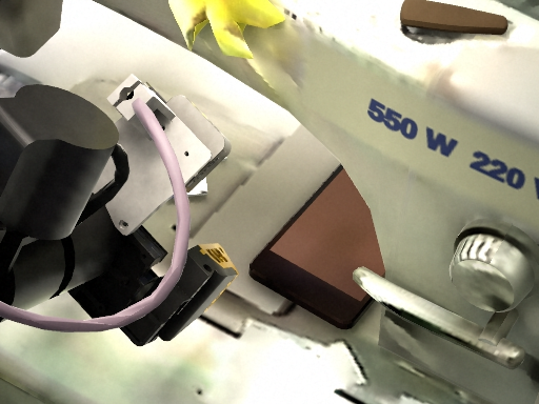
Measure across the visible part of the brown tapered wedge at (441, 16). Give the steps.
Physical size ≈ 6.0 cm
Opposite edges: (400, 11), (508, 25)
Apparent size = sqrt((508 - 400)^2 + (25 - 11)^2) = 109 px
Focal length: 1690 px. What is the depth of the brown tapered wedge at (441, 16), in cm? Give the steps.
Distance = focal length * physical size / apparent size = 1690 * 6.0 / 109 = 93.0 cm
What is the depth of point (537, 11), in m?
0.952
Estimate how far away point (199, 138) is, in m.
0.942
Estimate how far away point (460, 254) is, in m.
0.944
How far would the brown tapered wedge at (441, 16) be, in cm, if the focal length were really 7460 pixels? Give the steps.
Distance = focal length * physical size / apparent size = 7460 * 6.0 / 109 = 410.6 cm
